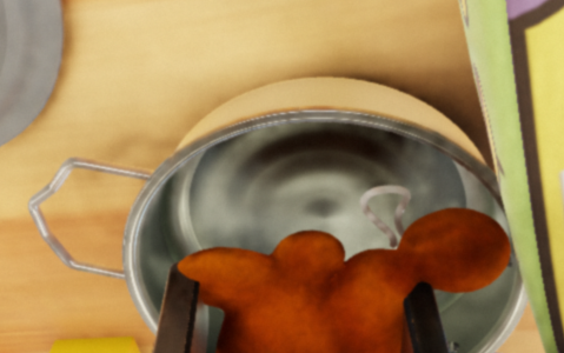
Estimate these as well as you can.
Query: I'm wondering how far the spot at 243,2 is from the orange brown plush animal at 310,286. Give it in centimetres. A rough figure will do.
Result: 7 cm.
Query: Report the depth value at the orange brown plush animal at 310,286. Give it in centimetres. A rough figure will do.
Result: 14 cm.
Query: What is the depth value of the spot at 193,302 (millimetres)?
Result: 131 mm.
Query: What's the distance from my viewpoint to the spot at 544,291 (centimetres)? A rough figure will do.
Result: 8 cm.
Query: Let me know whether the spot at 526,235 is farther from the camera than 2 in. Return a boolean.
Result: True
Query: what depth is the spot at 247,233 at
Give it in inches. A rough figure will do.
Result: 7 in.
